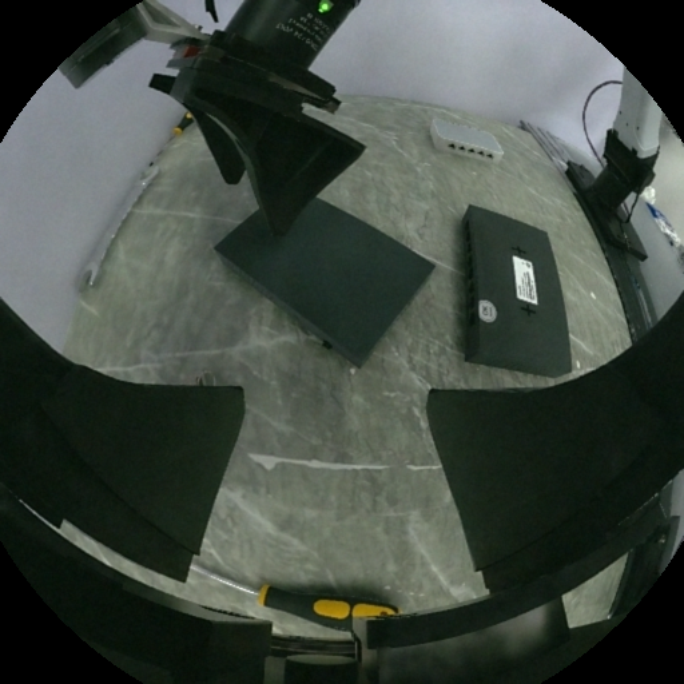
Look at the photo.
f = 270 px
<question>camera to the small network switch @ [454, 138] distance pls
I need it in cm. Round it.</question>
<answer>About 28 cm.</answer>
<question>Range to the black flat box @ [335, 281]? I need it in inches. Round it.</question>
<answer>Close to 8 in.</answer>
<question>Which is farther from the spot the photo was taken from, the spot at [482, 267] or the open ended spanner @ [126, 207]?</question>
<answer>The open ended spanner @ [126, 207] is further away.</answer>
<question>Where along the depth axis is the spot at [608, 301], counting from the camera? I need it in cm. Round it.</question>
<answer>23 cm from the camera.</answer>
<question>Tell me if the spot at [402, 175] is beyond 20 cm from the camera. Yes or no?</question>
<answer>Yes</answer>
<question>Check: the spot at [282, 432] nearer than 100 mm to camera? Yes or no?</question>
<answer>No</answer>
